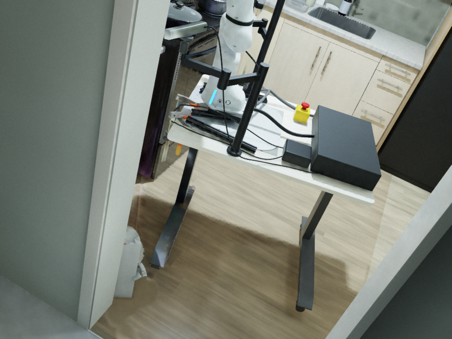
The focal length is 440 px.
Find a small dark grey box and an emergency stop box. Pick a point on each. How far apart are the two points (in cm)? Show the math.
Small dark grey box: pixel (304, 154), depth ≈ 186.3 cm
Emergency stop box: pixel (301, 113), depth ≈ 217.1 cm
Gap across the image ≈ 21.9 cm
Depth gap = 217.1 - 186.3 = 30.8 cm
Distance = √(gap across the image² + depth gap²) = √(21.9² + 30.8²) = 37.8 cm
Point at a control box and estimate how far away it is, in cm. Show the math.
Location: (340, 136)
Opposite edges: (313, 137), (378, 159)
Size in the image = √((378 - 313)² + (159 - 137)²) = 69 px
Actual size ≈ 29.2 cm
Distance = focal length · actual size / size in the image = 440 · 29.2 / 69 = 186.2 cm
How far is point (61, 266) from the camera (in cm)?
175.2
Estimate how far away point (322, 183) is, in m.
1.82
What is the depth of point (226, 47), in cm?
187.6
